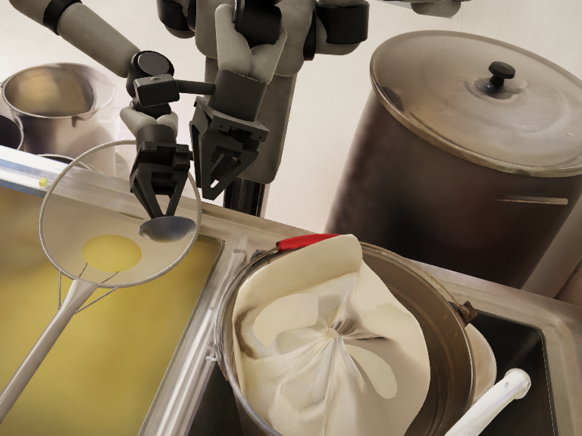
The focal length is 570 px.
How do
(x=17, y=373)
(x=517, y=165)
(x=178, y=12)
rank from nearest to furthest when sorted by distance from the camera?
(x=17, y=373)
(x=517, y=165)
(x=178, y=12)

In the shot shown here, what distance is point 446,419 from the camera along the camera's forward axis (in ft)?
2.23

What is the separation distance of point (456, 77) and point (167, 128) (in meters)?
0.53

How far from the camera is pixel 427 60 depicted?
41.25 inches

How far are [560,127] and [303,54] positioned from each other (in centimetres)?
45.5

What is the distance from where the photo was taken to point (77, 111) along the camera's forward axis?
6.627ft

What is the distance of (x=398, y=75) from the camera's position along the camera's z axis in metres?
1.01

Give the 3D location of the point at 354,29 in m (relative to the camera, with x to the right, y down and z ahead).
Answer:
(0.108, -0.321, 0.963)

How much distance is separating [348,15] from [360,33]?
4.0cm

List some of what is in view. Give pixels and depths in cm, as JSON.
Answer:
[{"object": "strainer", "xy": [68, 222], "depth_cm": 93.1}, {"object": "large round lid", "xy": [435, 83], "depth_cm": 98.6}, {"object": "sink basin", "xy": [201, 238], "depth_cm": 96.2}, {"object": "round silver disc", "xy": [161, 228], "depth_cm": 73.0}, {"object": "white tap spout", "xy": [477, 417], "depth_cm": 46.4}]

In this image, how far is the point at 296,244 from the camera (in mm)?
783

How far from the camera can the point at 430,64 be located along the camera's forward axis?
103.5 cm

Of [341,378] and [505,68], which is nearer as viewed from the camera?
[341,378]

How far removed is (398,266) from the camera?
31.52 inches

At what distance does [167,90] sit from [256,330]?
0.30 meters

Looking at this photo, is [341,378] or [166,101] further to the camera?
[341,378]

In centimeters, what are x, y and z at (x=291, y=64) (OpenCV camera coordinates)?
(0.1, -26.7, 98.3)

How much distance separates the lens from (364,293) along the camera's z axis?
0.68 m
